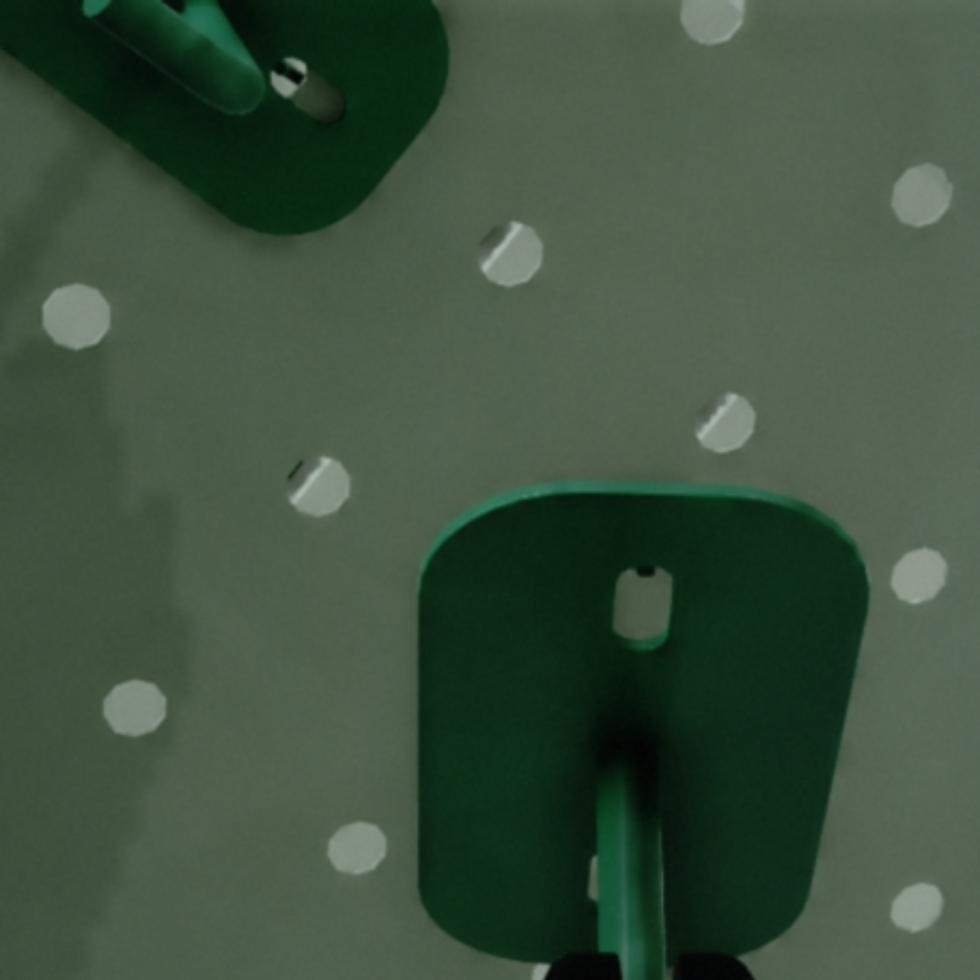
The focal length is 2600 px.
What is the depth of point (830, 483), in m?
0.235
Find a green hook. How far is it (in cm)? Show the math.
Location: (696, 838)
Edge pixels: (418, 805), (811, 886)
Apparent size = sqrt((811 - 418)^2 + (886 - 805)^2) = 401 px
True size ≈ 2.5 cm
Distance = focal length * true size / apparent size = 2600 * 2.5 / 401 = 16.2 cm
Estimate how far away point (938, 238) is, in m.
0.227
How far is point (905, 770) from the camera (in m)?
0.251
